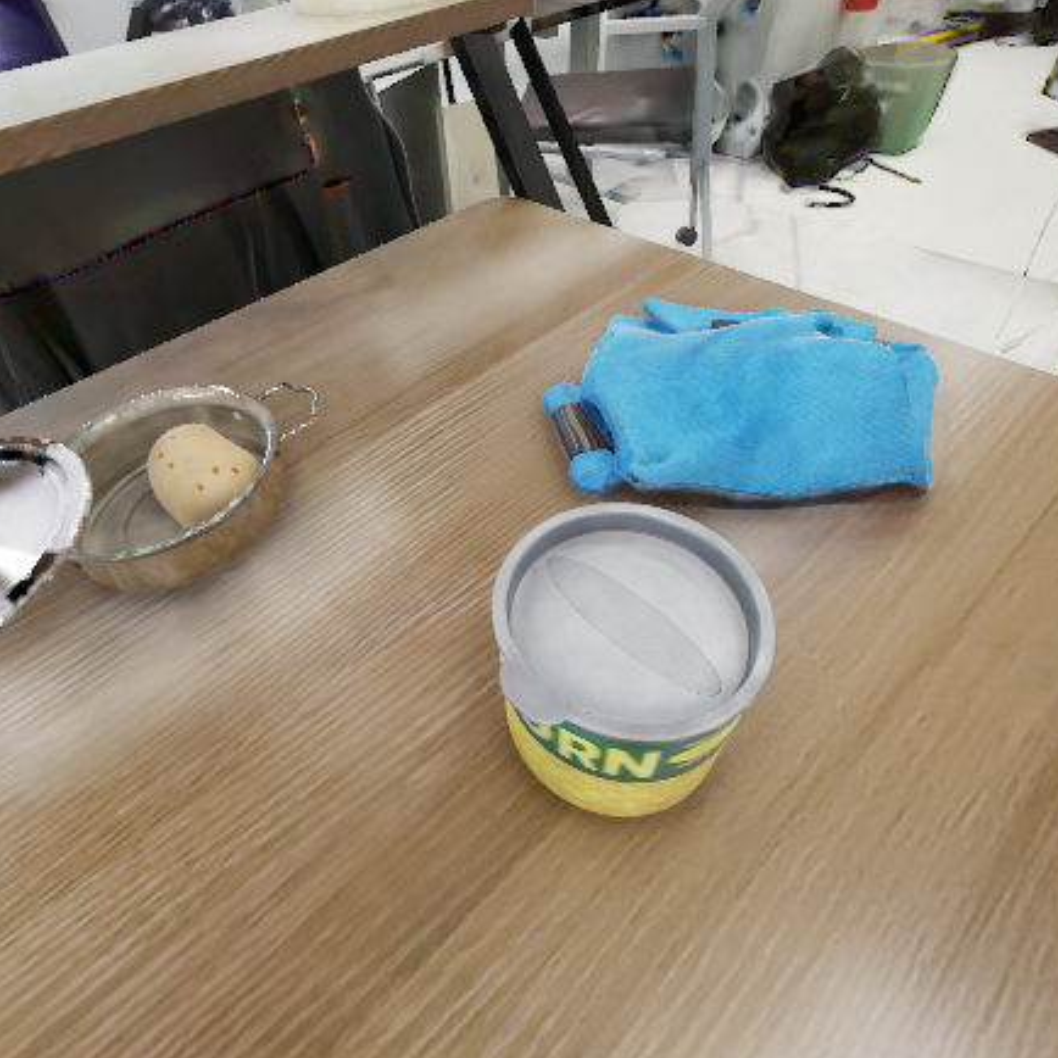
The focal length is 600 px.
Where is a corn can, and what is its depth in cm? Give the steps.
Position in the image: (625, 793)
Edges: (519, 753), (709, 769)
Size in the image = sqrt((709 - 519)**2 + (769 - 753)**2) = 191 px
True size ~ 5.0 cm
Distance from the camera = focal length * true size / size in the image = 600 * 5.0 / 191 = 15.7 cm
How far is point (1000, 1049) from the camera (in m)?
0.127
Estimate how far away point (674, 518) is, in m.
0.160
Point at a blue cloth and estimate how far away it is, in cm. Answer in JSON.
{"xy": [769, 383], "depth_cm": 21.6}
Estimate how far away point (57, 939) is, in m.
0.158
